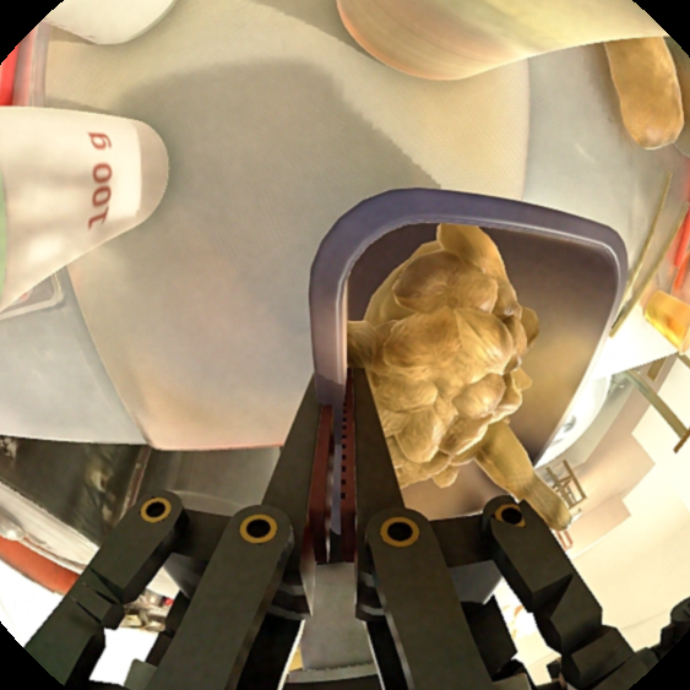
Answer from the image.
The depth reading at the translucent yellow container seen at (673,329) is 20.8 cm.
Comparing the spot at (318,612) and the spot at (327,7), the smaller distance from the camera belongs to the spot at (327,7).
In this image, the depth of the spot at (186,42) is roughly 8.2 cm.
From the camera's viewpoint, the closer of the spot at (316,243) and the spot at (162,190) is the spot at (162,190).
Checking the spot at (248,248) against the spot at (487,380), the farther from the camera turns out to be the spot at (248,248).
